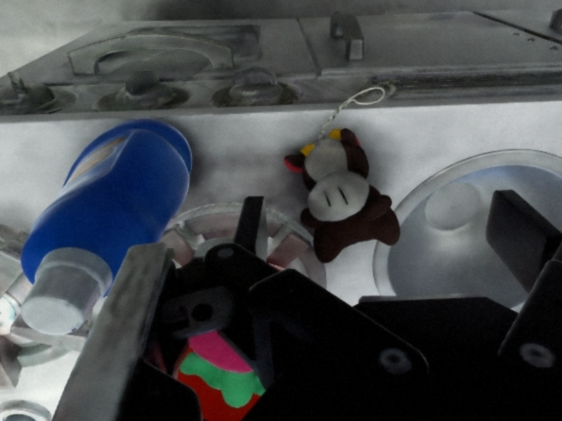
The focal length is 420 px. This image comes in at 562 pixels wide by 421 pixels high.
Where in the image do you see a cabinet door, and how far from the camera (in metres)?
[419, 41], 0.414 metres

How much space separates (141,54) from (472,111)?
0.34 metres

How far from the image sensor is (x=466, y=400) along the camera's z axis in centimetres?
7.1

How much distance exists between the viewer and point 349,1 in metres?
0.60

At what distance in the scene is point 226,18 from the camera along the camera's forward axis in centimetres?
61.3

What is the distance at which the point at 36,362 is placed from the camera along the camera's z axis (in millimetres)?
332

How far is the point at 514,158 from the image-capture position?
0.847 ft

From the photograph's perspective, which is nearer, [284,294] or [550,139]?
[284,294]

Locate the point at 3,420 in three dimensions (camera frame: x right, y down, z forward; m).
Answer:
(-0.238, 0.181, 0.377)

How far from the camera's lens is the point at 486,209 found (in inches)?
13.87

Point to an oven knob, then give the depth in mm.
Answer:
(20, 90), 272 mm

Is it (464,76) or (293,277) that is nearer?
(293,277)

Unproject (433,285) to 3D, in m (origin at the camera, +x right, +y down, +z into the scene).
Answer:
(0.134, 0.066, 0.359)

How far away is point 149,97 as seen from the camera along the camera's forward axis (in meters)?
0.27

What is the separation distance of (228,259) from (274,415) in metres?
0.05

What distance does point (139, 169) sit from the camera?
0.19 metres

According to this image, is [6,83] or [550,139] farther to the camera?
[6,83]

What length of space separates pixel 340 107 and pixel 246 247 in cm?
14.0

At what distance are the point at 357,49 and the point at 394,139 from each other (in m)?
0.13
